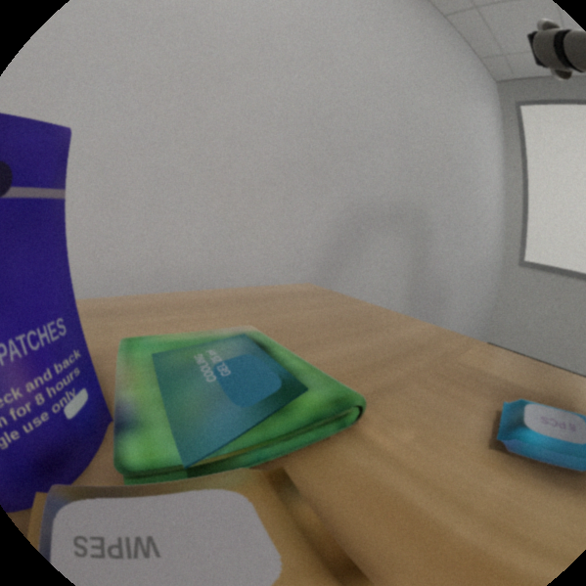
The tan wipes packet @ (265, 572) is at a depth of 1.7 inches.
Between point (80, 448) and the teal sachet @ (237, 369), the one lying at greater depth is the teal sachet @ (237, 369).
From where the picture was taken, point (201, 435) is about 4.1 inches away.
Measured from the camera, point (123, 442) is 3.6 inches away.
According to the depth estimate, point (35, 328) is 3.3 inches from the camera.
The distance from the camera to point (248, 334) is 9.4 inches.
